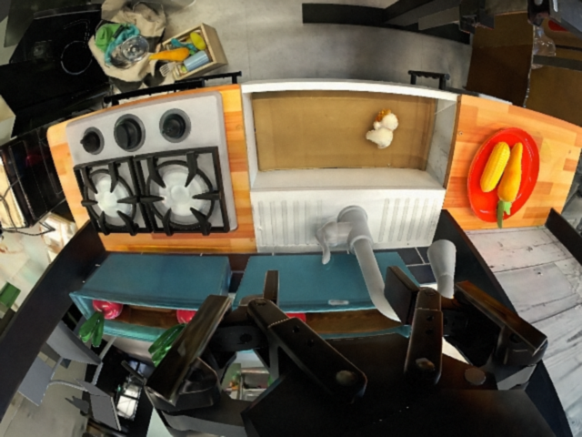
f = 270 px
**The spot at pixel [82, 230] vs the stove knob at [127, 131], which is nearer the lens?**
the stove knob at [127, 131]

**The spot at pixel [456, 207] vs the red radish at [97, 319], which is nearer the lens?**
the red radish at [97, 319]

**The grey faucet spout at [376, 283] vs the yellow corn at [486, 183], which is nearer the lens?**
the grey faucet spout

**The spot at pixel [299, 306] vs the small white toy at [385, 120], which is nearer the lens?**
the spot at pixel [299, 306]

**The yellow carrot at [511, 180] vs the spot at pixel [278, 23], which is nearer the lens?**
the yellow carrot at [511, 180]

